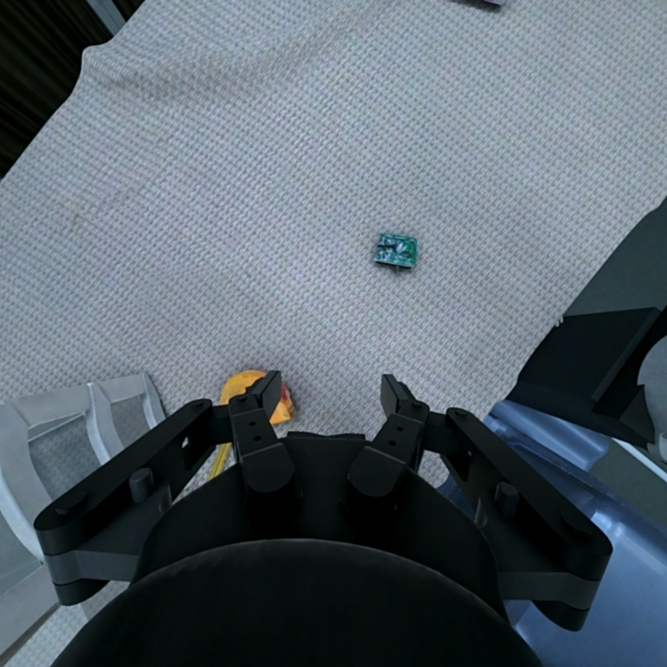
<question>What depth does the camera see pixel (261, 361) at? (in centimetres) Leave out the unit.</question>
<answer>28.2</answer>
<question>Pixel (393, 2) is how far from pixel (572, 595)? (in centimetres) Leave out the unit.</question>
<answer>56.1</answer>
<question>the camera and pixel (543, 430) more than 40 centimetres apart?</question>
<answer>yes</answer>
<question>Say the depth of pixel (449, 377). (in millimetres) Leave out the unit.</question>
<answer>276</answer>
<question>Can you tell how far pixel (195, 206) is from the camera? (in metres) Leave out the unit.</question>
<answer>0.291</answer>
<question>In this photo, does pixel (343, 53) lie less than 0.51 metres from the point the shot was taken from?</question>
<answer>yes</answer>
